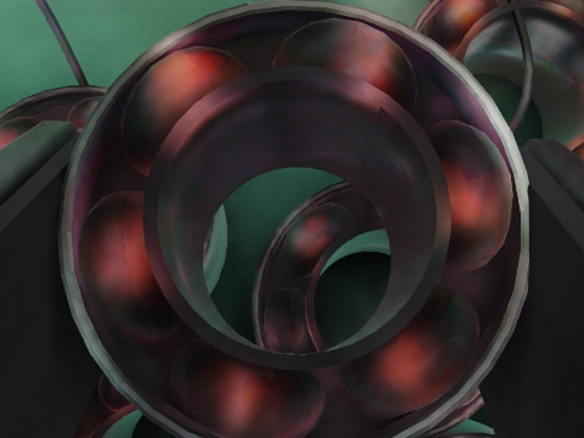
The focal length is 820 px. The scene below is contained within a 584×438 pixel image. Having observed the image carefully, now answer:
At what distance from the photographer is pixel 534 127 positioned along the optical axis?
17.4 centimetres

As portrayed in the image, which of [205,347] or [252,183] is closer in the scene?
[205,347]

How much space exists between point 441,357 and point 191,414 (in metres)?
0.023

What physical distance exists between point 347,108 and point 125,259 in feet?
0.084

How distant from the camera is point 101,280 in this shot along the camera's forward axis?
7.4 cm

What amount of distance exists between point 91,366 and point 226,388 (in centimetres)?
2.5

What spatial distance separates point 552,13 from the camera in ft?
0.457

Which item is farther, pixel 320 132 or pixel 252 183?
pixel 252 183

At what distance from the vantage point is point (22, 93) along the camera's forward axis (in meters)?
0.174

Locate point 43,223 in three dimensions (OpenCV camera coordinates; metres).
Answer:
(-0.022, 0.000, 0.073)

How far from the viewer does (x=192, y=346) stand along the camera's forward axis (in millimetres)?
78

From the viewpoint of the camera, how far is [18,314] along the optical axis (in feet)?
0.220

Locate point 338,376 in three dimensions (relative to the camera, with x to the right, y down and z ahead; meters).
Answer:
(0.005, 0.016, 0.080)

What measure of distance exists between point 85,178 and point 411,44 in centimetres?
3.5

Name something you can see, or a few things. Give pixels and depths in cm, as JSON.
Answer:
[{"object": "stator", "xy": [436, 219], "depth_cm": 7.2}]

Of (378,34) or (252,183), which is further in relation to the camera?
(252,183)

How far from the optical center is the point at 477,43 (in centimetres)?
15.0

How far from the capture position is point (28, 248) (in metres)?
0.069
